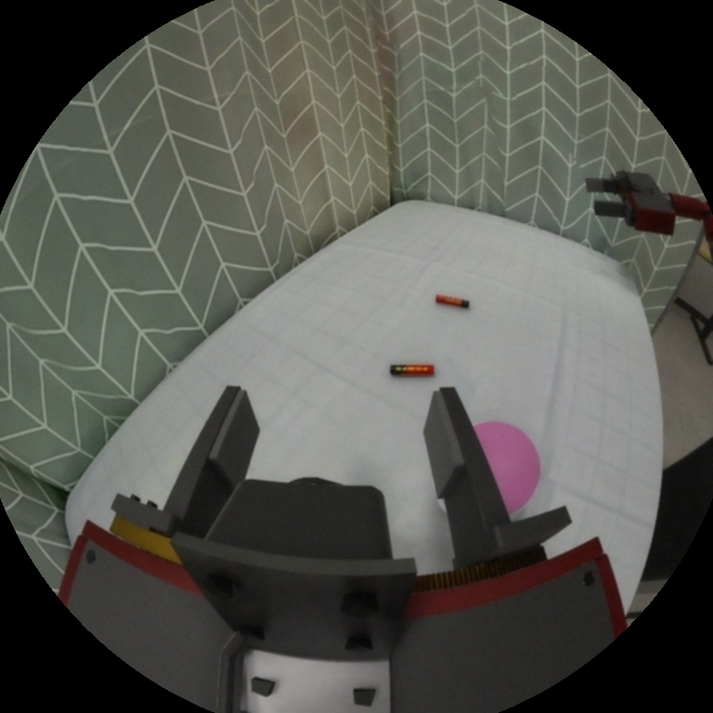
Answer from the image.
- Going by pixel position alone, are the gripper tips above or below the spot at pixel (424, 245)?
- Below.
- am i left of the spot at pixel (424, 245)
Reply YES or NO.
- YES.
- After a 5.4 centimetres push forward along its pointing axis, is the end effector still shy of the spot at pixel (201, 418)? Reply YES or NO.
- YES.
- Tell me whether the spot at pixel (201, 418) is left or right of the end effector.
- Left.
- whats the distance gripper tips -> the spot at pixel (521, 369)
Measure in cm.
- 22.3 centimetres.
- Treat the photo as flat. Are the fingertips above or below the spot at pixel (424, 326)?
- Below.
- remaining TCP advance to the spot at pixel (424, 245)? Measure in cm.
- 38.7 centimetres.
